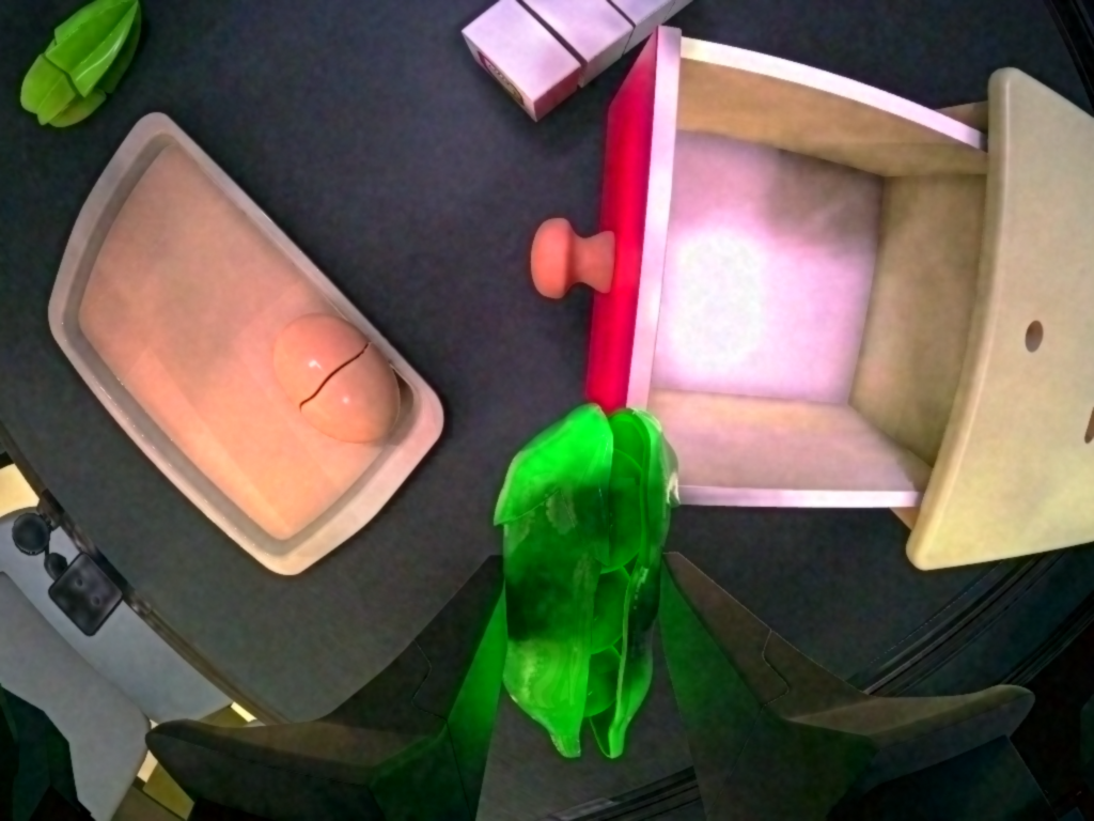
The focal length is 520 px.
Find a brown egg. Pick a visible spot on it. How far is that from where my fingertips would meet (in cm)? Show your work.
Where the fingertips would meet: pixel (576, 574), depth ≈ 11.2 cm
Brown egg: pixel (347, 409), depth ≈ 18.6 cm
Ahead = object depth - fingertip depth = 18.6 - 11.2 = 7.4 cm
Right of the fingertips ≈ -8.1 cm
Down from the fingertips ≈ -3.6 cm
Straight-line distance = sqrt(ahead^2 + right^2 + down^2) = sqrt(7.4^2 + (-8.1)^2 + (-3.6)^2) = 11.5 cm
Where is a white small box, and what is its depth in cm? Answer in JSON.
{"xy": [517, 39], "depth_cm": 14.4}
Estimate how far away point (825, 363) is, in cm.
20.5
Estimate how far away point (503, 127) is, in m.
0.189
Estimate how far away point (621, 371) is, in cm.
12.8
